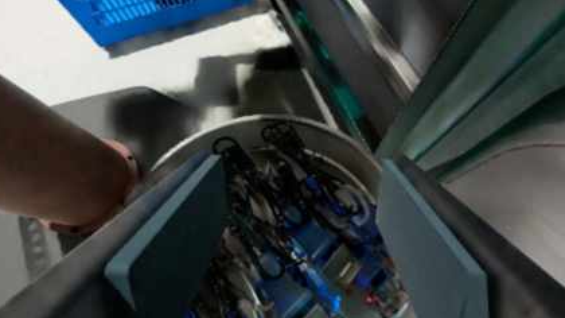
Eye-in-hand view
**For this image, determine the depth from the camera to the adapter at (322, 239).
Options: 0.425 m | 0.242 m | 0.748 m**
0.242 m

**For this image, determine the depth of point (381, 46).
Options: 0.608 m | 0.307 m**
0.307 m

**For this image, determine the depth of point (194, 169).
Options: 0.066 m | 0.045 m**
0.066 m

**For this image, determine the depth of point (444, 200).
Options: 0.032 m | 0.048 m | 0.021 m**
0.048 m

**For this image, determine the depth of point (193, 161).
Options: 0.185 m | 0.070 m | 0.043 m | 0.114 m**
0.070 m

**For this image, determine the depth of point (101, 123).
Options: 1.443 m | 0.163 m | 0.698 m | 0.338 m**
0.698 m

